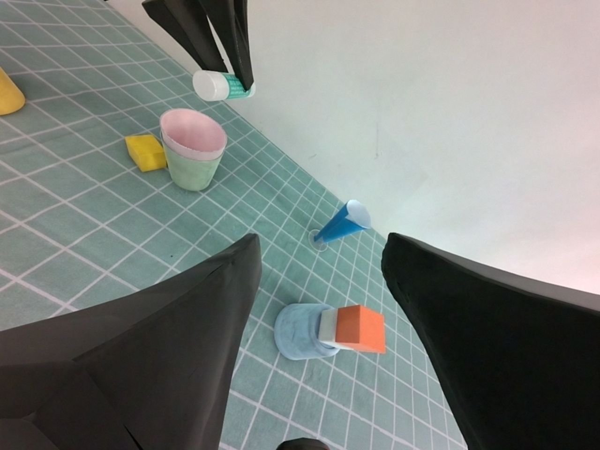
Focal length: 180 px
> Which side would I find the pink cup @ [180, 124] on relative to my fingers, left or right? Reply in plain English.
Left, judging by the image.
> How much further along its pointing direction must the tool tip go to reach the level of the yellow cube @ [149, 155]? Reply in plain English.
About 203mm, forward only.
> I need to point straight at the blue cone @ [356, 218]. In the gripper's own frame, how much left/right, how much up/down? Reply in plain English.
Move 94mm to the right and 71mm down.
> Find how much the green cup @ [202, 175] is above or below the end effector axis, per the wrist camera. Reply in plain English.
Nudge it 12mm up.
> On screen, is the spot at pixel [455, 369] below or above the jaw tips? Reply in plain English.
The spot at pixel [455, 369] appears below the jaw tips in the camera image.
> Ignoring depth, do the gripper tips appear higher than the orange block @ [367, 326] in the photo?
Yes.
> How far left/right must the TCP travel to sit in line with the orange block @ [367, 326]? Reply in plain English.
My estimate is 55mm to the right.
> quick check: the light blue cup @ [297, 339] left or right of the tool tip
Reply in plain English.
Left, no doubt.
